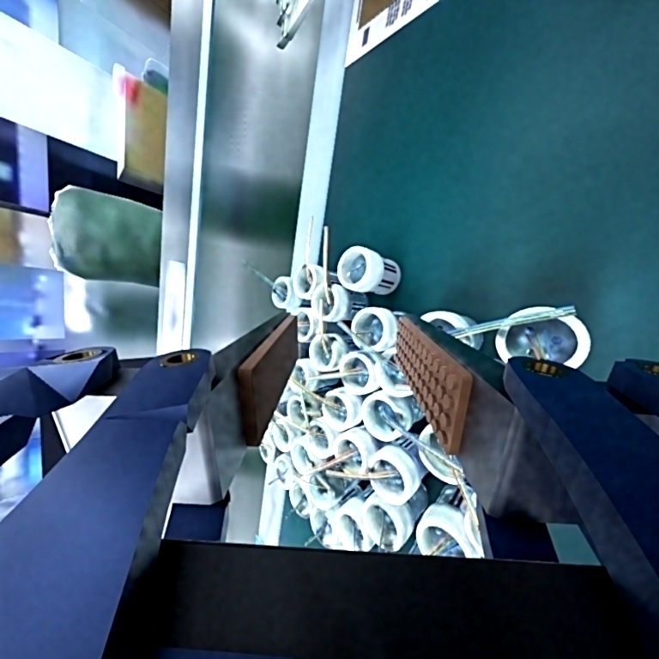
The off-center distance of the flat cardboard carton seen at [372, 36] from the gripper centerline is 0.027m to the right.
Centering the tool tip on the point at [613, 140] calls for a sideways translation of 0.152m to the right.
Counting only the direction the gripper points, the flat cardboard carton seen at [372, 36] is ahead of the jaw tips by 0.221m.
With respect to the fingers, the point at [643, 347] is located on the right.
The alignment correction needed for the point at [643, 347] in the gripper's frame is 0.162m to the right and 0.013m down.
